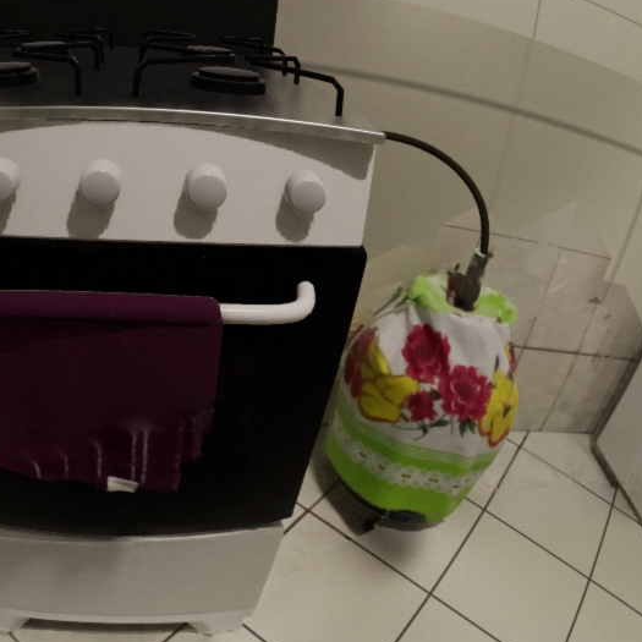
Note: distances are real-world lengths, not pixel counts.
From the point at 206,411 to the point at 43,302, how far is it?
185 mm

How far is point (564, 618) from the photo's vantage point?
1.191m

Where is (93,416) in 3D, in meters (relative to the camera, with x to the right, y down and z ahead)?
(-0.222, 0.092, 0.556)

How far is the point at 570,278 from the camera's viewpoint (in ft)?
4.920

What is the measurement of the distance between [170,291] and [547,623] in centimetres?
111.9

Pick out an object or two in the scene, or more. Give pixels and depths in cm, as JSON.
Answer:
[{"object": "plum hand towel", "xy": [140, 366], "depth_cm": 52.5}]

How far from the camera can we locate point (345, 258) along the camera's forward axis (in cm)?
62.3

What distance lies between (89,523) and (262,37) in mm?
847

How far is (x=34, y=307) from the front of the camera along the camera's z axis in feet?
1.541

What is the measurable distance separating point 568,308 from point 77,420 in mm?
1355

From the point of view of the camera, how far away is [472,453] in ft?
3.787

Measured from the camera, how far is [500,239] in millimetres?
1395

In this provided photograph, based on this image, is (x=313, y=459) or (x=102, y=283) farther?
(x=313, y=459)

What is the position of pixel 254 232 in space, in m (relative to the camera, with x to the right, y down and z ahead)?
(-0.059, -0.081, 0.556)

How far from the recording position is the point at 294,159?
0.546m

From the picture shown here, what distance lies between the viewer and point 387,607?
3.670ft
